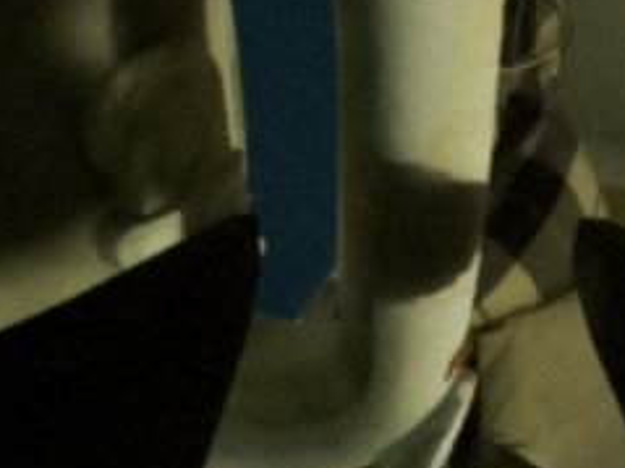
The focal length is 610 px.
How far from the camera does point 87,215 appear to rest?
13.9cm

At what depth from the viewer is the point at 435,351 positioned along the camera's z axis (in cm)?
12.2

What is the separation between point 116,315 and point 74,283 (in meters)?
0.083

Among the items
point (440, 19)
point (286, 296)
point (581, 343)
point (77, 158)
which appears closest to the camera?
point (440, 19)

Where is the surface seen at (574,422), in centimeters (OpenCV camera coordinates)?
(33.8, 24.2, 78.2)

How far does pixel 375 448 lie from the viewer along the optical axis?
0.144 m

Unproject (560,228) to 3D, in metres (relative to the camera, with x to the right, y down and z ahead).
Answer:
(0.318, -0.007, 0.760)

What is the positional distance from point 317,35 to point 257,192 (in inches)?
3.15

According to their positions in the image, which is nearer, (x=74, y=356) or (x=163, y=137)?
(x=74, y=356)

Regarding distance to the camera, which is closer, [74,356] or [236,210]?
[74,356]

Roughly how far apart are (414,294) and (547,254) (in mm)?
689

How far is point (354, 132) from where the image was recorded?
0.098 metres

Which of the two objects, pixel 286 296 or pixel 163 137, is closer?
pixel 163 137

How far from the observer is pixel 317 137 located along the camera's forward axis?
315 mm

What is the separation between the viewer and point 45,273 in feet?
0.461

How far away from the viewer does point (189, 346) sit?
8.0cm

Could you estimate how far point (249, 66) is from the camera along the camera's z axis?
0.817 feet

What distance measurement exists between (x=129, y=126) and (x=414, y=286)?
0.066 m

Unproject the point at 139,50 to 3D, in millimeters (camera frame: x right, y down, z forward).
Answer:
(-36, -39, 131)

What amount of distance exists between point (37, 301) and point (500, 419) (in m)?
0.709

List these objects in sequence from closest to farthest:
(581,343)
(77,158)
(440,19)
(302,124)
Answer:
1. (440,19)
2. (77,158)
3. (302,124)
4. (581,343)

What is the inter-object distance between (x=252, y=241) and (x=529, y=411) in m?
0.738

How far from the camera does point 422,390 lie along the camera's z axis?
129 millimetres
